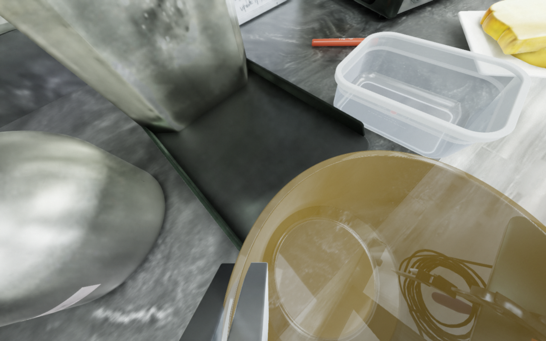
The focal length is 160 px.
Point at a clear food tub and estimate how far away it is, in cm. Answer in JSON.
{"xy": [480, 91], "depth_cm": 20.7}
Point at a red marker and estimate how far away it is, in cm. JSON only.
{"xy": [340, 42], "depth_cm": 32.1}
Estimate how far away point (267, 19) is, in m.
0.408
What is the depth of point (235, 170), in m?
0.215
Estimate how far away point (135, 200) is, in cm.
17.0
